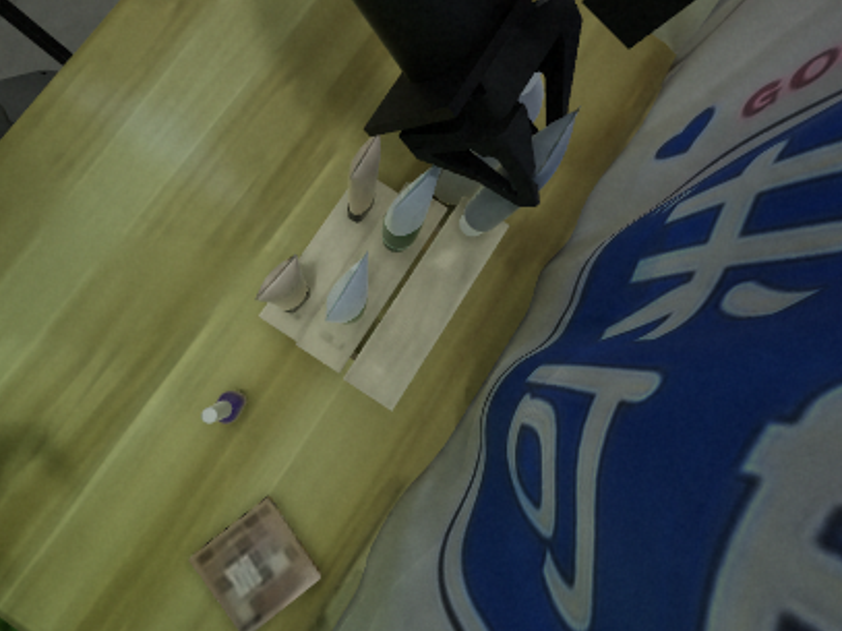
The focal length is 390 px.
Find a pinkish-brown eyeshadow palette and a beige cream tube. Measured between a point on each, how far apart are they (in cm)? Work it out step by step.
Pinkish-brown eyeshadow palette: pixel (259, 549), depth ~ 41.3 cm
Beige cream tube: pixel (294, 286), depth ~ 31.7 cm
Gap in the image plane ~ 27.5 cm
Depth gap = 41.3 - 31.7 = 9.6 cm
Total distance = sqrt(gap in the image plane**2 + depth gap**2) = sqrt(27.5**2 + 9.6**2) = 29.1 cm
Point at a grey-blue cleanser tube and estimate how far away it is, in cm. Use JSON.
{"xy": [551, 137], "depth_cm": 21.2}
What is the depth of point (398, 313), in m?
0.34
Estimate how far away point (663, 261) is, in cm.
24.5
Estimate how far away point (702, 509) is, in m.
0.11
